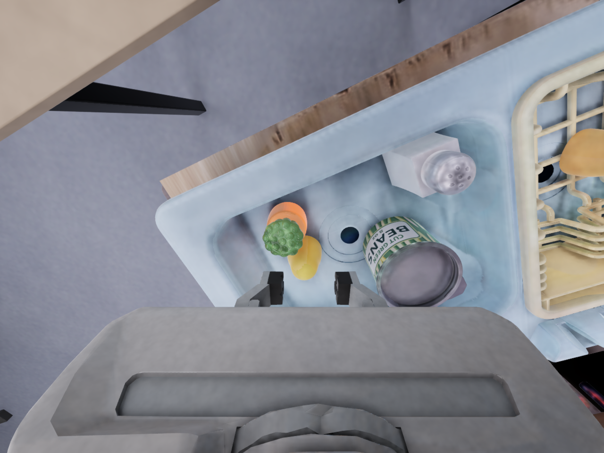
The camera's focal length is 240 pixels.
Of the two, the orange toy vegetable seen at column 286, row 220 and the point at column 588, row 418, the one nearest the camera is the point at column 588, row 418.
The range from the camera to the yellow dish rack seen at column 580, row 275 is 19.4 centimetres.
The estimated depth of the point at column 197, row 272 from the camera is 18.8 centimetres.
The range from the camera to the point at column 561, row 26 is 12.8 centimetres.
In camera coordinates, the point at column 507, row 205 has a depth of 17.2 centimetres.
